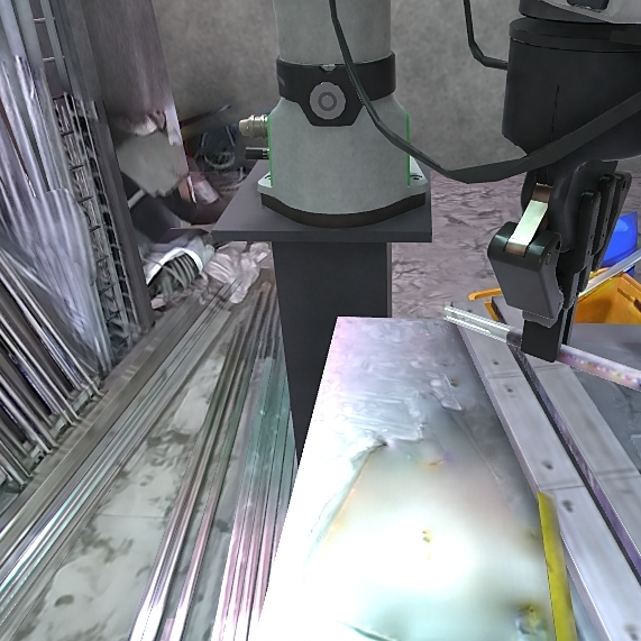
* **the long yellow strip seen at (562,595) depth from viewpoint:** 0.9 feet.
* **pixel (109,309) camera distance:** 6.4 feet.
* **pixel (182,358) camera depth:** 6.4 feet.
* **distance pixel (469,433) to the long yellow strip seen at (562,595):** 0.4 feet.
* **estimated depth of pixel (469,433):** 1.3 feet.
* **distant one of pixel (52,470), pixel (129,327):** Pixel (129,327).
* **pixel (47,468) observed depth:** 5.1 feet.
